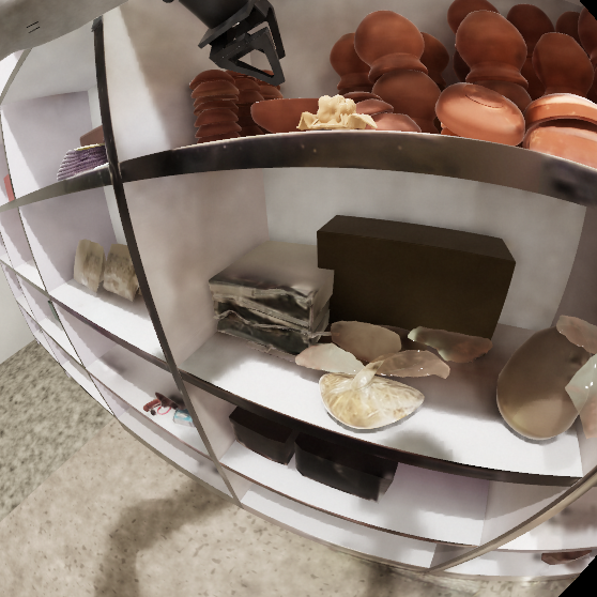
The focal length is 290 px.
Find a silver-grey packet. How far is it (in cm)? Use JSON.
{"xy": [286, 279], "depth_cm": 45.1}
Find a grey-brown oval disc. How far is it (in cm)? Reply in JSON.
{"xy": [572, 386], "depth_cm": 18.0}
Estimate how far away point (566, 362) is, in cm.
19.8
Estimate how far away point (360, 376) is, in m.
0.326
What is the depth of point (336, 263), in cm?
45.4
